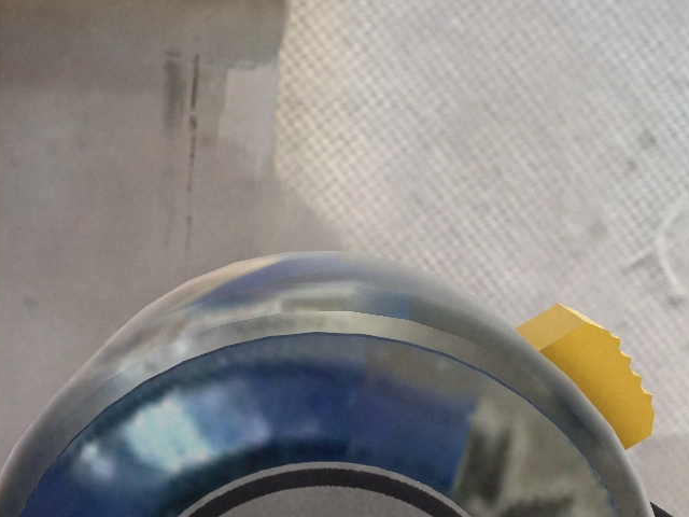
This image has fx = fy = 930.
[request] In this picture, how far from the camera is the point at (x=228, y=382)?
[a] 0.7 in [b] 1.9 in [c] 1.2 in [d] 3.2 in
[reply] d
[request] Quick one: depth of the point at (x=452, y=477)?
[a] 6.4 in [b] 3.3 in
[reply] b
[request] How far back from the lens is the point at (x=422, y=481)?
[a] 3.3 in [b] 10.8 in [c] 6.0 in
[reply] a
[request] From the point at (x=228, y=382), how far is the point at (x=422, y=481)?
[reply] 0.8 in
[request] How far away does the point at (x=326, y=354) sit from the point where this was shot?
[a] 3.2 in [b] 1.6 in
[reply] a
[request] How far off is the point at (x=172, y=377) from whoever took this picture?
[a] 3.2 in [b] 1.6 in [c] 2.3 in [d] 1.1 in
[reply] a
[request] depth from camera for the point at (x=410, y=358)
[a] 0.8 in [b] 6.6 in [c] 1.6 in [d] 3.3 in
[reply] d
